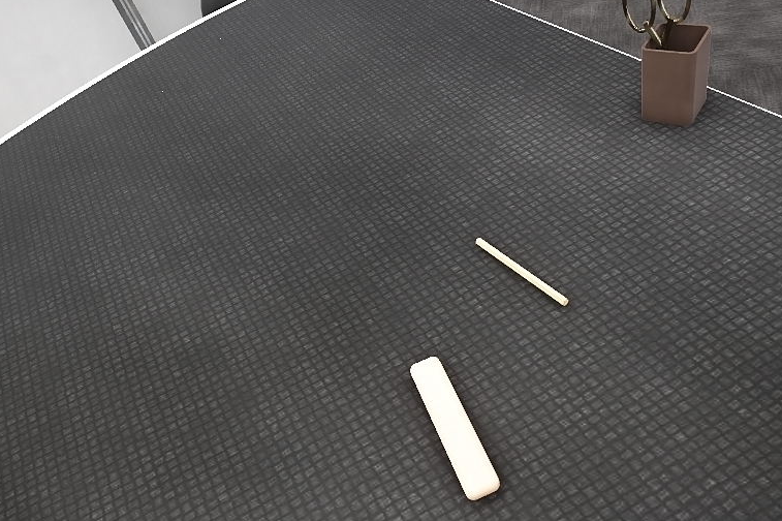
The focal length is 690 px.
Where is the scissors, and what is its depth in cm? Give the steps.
Pixel: (673, 20)
Opposite edges: (622, 6), (690, 6)
Size in pixels = 690 − 622 = 68 px
Actual size ≈ 5.4 cm
Depth = focal length × actual size / size in pixels = 690 × 5.4 / 68 = 54.8 cm
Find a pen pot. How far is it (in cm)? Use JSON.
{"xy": [676, 78], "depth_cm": 57.6}
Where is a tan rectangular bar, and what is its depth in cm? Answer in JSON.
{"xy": [433, 379], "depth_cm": 47.2}
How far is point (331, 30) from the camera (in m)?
0.869
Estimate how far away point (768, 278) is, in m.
0.483
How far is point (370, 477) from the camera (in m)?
0.449
